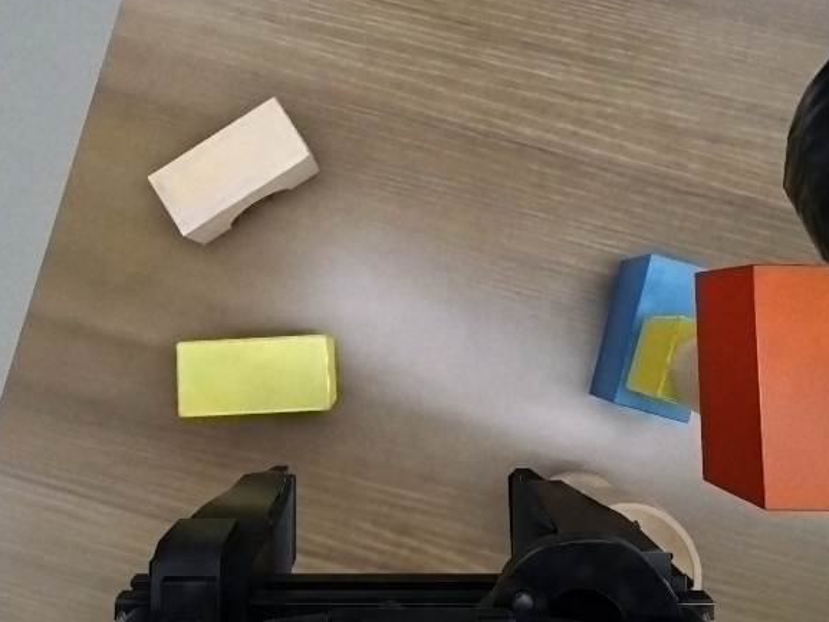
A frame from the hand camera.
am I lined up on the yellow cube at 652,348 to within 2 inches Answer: no
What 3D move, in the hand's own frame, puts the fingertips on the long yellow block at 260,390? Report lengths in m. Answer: left 0.052, then up 0.015, then forward 0.091
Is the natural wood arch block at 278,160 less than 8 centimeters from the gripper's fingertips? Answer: no
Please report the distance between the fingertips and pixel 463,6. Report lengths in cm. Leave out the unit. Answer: 22.7
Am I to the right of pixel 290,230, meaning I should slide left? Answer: yes
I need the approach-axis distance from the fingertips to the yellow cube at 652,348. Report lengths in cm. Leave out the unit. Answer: 7.2
